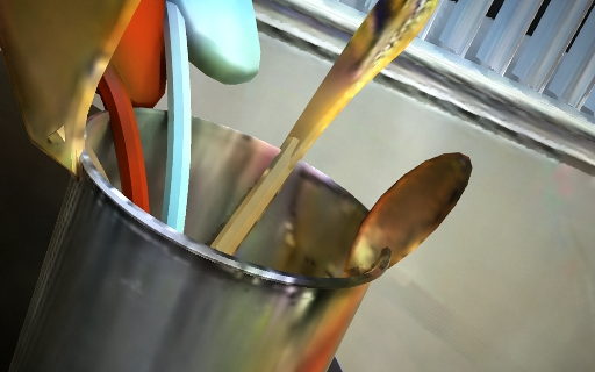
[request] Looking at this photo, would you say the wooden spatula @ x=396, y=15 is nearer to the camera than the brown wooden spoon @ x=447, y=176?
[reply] Nope.
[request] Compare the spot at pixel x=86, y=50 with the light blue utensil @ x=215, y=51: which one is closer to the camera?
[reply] The spot at pixel x=86, y=50 is nearer the lens.
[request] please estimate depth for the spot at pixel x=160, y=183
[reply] Roughly 378 mm.
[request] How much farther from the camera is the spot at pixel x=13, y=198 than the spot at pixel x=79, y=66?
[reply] The spot at pixel x=13, y=198 sits 281 mm further back.
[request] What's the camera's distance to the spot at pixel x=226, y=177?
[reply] It's 386 mm away.
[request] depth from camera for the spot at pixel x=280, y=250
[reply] Roughly 389 mm.
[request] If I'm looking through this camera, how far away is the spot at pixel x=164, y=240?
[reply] The camera is 263 mm from the spot at pixel x=164, y=240.
